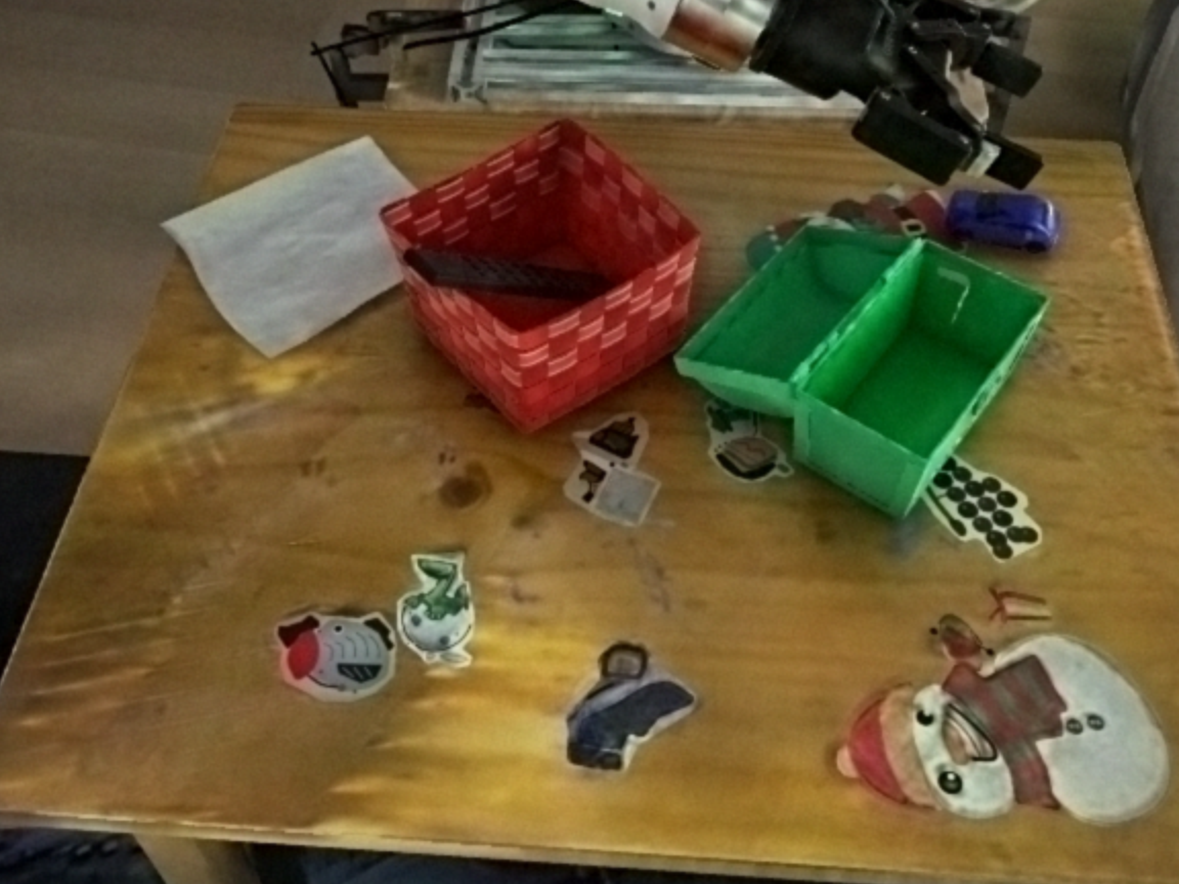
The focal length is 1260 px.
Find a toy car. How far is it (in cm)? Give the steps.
Pixel: (985, 213)
Edge pixels: (945, 208), (1059, 228)
Span in pixels = sqrt((1059 - 945)^2 + (228 - 208)^2) = 116 px
Real span ≈ 6.9 cm
Distance = focal length * real span / span in pixels = 1260 * 6.9 / 116 = 74.9 cm
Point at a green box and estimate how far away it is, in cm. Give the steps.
Pixel: (815, 328)
Edge pixels: (765, 263), (978, 419)
Span in pixels = sqrt((978 - 765)^2 + (419 - 263)^2) = 264 px
Real span ≈ 15.3 cm
Distance = focal length * real span / span in pixels = 1260 * 15.3 / 264 = 73.0 cm
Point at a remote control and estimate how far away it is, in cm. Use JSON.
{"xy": [512, 281], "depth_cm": 66.3}
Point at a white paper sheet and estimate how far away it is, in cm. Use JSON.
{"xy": [263, 273], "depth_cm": 76.7}
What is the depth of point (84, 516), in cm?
65.8
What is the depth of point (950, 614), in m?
0.62
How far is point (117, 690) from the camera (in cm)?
59.6
